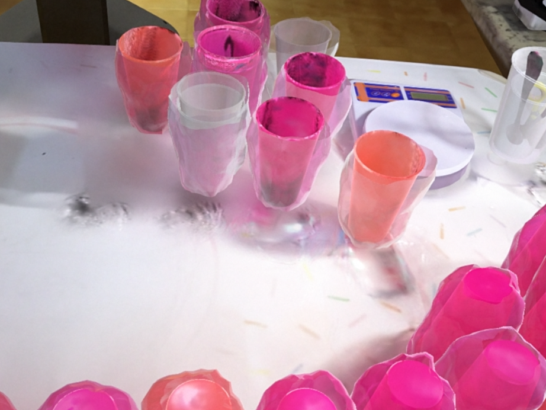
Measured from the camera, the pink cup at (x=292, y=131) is 78.4 cm away.
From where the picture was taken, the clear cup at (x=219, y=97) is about 77.0 cm away.
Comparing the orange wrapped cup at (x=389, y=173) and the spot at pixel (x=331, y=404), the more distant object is the orange wrapped cup at (x=389, y=173).
